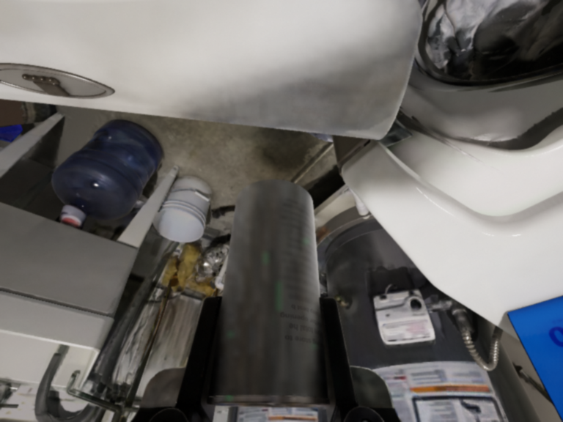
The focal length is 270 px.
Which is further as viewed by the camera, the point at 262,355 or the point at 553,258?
the point at 553,258

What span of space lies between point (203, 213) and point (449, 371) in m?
1.084

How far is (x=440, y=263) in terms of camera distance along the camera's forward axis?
28.8cm

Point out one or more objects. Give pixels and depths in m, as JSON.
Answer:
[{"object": "white bucket", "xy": [178, 218], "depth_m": 1.423}, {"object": "blue water jug", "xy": [111, 194], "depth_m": 0.942}, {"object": "salt container", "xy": [277, 372], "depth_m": 0.080}]

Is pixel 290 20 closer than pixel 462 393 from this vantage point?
Yes

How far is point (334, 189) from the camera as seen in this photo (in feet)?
4.607

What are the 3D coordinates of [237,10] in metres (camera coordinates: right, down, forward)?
(-0.024, -0.108, 0.145)

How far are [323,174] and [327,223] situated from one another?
0.434 meters

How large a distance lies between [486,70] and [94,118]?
1.389 meters

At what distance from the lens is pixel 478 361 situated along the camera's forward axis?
0.524m

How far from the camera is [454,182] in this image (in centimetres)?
26.9

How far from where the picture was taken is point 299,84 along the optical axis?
0.195 meters

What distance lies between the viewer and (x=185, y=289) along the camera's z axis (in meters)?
1.442

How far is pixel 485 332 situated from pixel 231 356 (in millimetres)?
836

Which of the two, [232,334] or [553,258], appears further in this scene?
[553,258]

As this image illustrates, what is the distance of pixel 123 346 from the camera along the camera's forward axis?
1.100m

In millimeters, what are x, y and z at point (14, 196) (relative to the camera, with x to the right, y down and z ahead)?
(-1203, -64, 1212)

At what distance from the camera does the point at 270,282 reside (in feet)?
0.319
